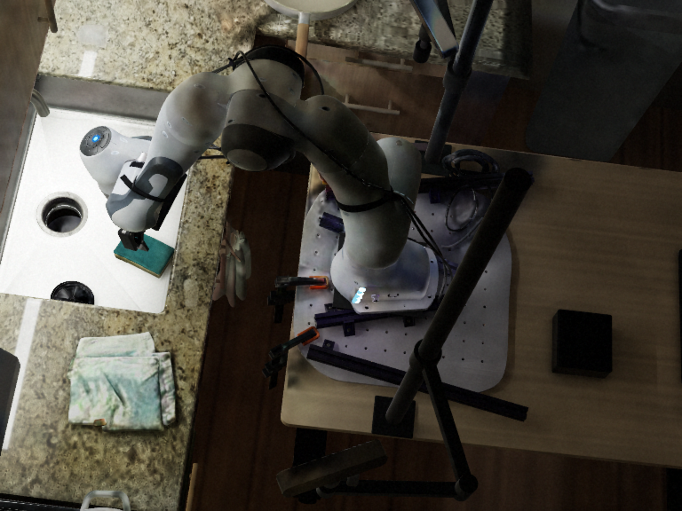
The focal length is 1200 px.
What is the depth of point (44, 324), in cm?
239.8
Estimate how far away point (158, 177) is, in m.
2.11
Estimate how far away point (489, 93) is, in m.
2.95
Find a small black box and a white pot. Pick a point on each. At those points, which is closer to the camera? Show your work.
Small black box: pixel (572, 352), depth: about 245.2 cm
White pot: pixel (119, 493), depth: about 212.9 cm
Compare the depths: 212.9 < 245.2
Closer to the camera: white pot
